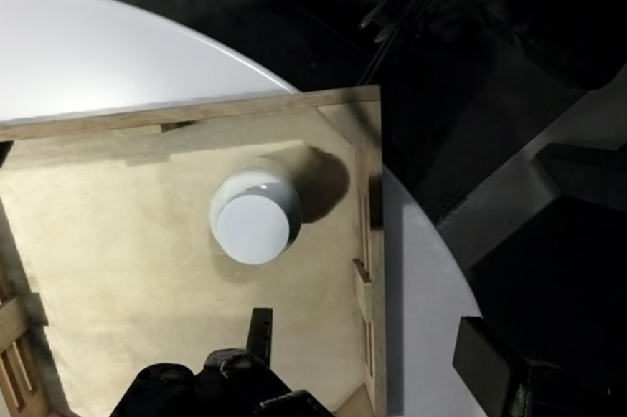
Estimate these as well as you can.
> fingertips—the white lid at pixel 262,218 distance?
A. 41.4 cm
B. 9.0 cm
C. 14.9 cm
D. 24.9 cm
B
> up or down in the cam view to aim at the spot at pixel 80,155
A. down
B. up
B
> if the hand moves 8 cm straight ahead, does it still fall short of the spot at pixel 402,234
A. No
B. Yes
B
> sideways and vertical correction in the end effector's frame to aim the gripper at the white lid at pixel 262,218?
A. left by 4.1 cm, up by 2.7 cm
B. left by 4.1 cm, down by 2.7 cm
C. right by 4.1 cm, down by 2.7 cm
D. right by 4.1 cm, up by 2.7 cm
A
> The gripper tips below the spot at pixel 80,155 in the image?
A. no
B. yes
B
